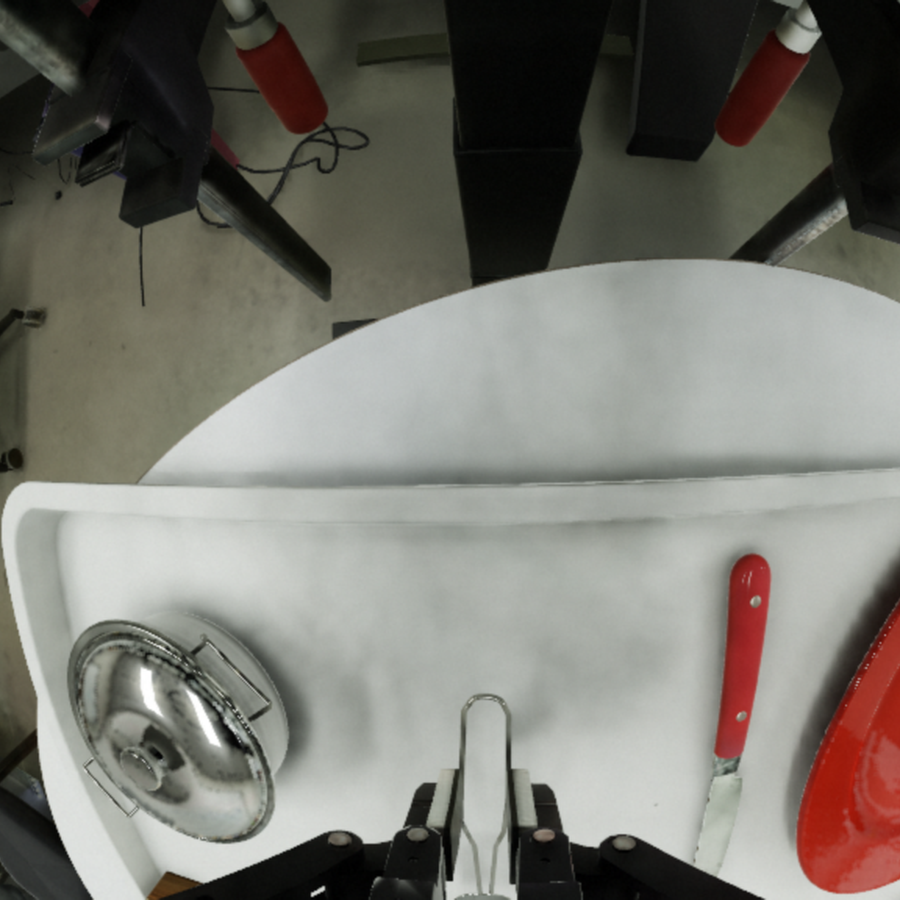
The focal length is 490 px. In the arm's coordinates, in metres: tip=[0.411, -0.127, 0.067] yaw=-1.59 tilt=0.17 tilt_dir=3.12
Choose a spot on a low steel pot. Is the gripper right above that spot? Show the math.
Low steel pot: pixel (189, 641)
Going straight down, the gripper lands at: (486, 735)
Error right in the picture ~ -0.107 m
Error up in the picture ~ 0.042 m
Picture right, in the arm's axes = (cos(yaw), sin(yaw)) = (cos(-1.59), sin(-1.59)) = (-0.019, -1.000)
Picture up, in the arm's axes = (-sin(yaw), cos(yaw)) = (1.000, -0.019)
Move = error right * picture right + error up * picture up = -0.107 * (-0.019, -1.000) + 0.042 * (1.000, -0.019) = (0.044, 0.106) m
New position = tip + move = (0.411, -0.127) + (0.044, 0.106) = (0.455, -0.021) m
Length of the move = sqrt(0.044**2 + 0.106**2) = 0.115 m
Lined up (within 0.02 m)? 0.115 >= 0.02, so no
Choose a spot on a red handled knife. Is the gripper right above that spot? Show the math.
Red handled knife: pixel (747, 574)
Going straight down, the gripper lands at: (486, 735)
Error right in the picture ~ 0.095 m
Error up in the picture ~ 0.068 m
Picture right, in the arm's axes = (cos(yaw), sin(yaw)) = (cos(-1.59), sin(-1.59)) = (-0.019, -1.000)
Picture up, in the arm's axes = (-sin(yaw), cos(yaw)) = (1.000, -0.019)
Move = error right * picture right + error up * picture up = 0.095 * (-0.019, -1.000) + 0.068 * (1.000, -0.019) = (0.066, -0.096) m
New position = tip + move = (0.411, -0.127) + (0.066, -0.096) = (0.477, -0.223) m
Length of the move = sqrt(0.066**2 + (-0.096)**2) = 0.116 m
Lined up (within 0.02 m)? 0.116 >= 0.02, so no
